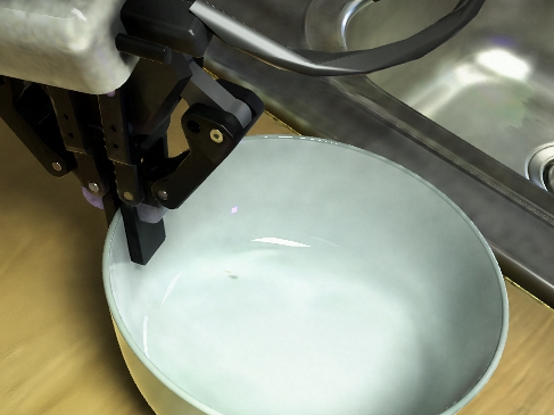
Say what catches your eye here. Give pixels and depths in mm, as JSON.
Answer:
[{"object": "bowl", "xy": [300, 284], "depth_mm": 433}]

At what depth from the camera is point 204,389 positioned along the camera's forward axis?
1.239 ft

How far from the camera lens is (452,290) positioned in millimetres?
404

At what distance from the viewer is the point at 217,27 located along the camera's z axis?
7.57 inches

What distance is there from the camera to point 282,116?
0.56 metres

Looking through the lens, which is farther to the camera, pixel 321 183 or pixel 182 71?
pixel 321 183

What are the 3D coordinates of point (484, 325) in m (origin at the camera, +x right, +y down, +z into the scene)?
(0.092, 0.053, 0.370)

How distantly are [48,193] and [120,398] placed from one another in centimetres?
13.8

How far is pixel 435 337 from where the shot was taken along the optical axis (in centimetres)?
40.7

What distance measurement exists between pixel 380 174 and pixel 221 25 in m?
0.24

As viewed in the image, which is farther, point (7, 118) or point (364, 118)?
point (364, 118)

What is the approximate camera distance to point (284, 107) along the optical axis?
0.56m

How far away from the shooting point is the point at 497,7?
0.85 metres

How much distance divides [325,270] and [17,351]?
0.16m

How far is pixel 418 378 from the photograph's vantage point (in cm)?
39.7

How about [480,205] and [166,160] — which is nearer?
[166,160]

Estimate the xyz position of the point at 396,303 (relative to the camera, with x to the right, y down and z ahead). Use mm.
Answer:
(62, 49, 430)

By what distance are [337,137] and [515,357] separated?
0.18 m
